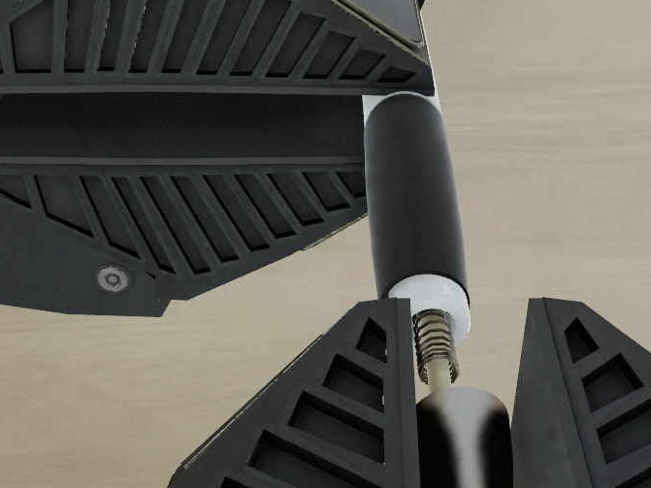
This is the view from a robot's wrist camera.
The black grip sleeve near (397, 147) sits 0.121 m from the camera.
The camera is separated from the small spring near (421, 357) by 0.096 m.
Between the spot at pixel (429, 430) and the spot at pixel (48, 470), the more distant from the lens is the spot at pixel (48, 470).
In this image, the depth of the spot at pixel (48, 235) is roughly 0.148 m.
From the camera's viewpoint, the closer of the spot at pixel (493, 482) and the spot at pixel (164, 45) is the spot at pixel (493, 482).
The z-distance from the camera to the spot at pixel (100, 284) is 0.153 m.
The direct distance between the spot at pixel (493, 482) and the black grip sleeve near (397, 147) works out to 0.051 m.
